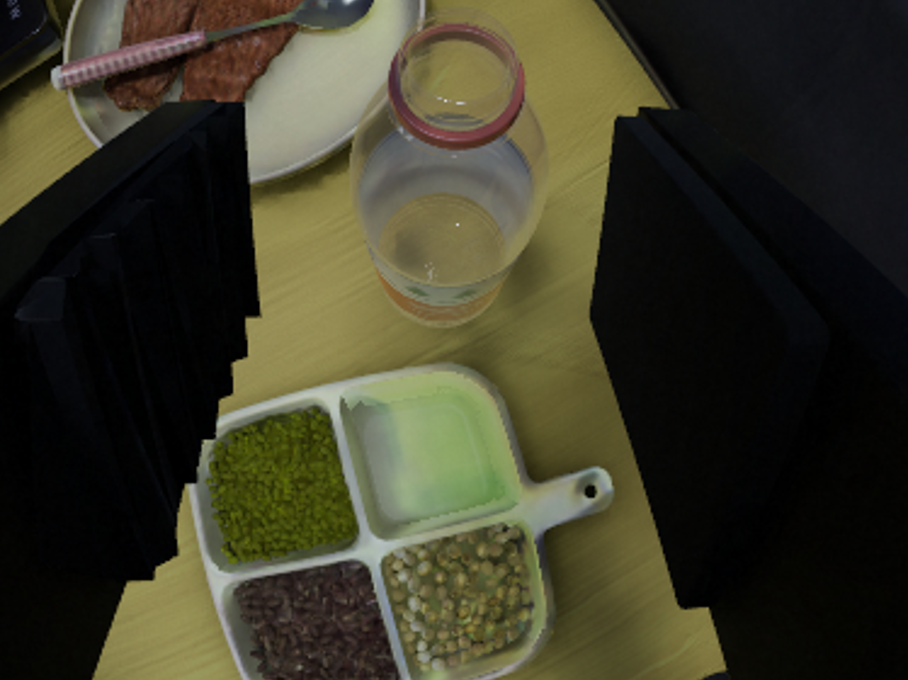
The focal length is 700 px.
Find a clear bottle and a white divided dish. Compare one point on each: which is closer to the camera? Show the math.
Clear bottle: pixel (462, 239), depth ≈ 18.9 cm
White divided dish: pixel (404, 443), depth ≈ 35.0 cm
Depths: 18.9 < 35.0
Closer to the camera: clear bottle
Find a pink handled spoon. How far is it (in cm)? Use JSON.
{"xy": [336, 3], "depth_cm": 37.8}
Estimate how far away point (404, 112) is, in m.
0.150
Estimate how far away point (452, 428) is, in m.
0.351
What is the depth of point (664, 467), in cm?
5.7
